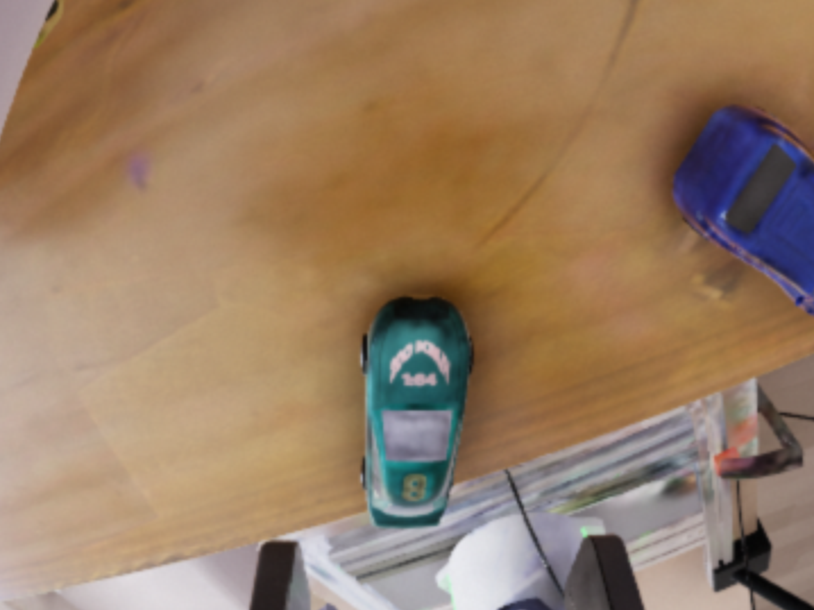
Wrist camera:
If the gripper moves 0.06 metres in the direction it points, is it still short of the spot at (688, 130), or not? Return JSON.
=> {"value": false}
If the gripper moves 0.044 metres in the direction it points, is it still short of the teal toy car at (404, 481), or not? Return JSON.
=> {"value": false}
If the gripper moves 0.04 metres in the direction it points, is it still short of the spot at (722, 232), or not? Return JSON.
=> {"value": false}
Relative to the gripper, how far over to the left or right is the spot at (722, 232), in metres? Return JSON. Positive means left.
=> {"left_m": -0.055}
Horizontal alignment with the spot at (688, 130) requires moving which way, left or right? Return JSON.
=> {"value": "right"}
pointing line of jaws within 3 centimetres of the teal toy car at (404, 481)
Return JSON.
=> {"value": true}
